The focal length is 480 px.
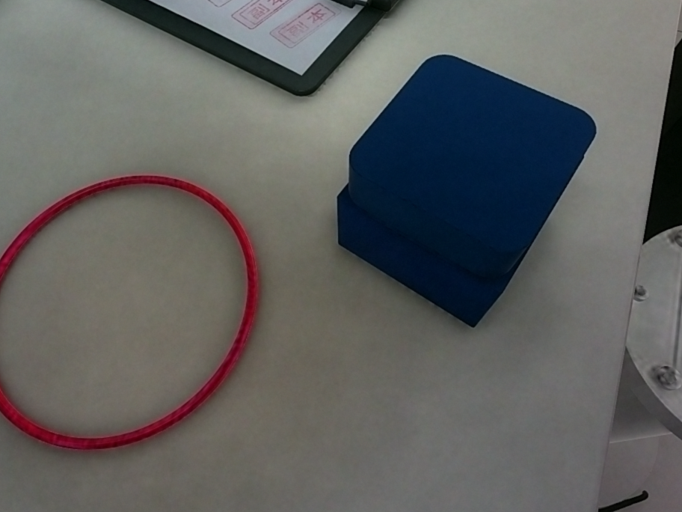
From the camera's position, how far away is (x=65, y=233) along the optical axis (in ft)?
0.67

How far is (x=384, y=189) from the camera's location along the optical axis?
14.8cm

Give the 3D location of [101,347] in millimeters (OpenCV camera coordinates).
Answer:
(-94, 36, 184)

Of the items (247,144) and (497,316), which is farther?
(247,144)

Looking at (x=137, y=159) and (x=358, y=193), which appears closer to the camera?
(x=358, y=193)

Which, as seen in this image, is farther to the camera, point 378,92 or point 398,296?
point 378,92

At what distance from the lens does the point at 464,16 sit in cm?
25.8

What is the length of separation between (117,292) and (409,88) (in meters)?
0.14

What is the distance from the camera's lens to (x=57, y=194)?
214 millimetres

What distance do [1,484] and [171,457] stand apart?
0.200 ft

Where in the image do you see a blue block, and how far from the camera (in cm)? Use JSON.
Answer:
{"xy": [465, 124], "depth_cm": 15.7}

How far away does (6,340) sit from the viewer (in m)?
0.19

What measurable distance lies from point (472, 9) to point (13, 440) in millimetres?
290

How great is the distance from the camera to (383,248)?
0.18 metres

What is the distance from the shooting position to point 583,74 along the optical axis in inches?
9.42

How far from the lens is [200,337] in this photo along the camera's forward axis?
0.611 feet

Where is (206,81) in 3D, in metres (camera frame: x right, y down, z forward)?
(-0.070, -0.091, 0.242)

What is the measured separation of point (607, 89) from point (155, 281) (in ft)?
0.73
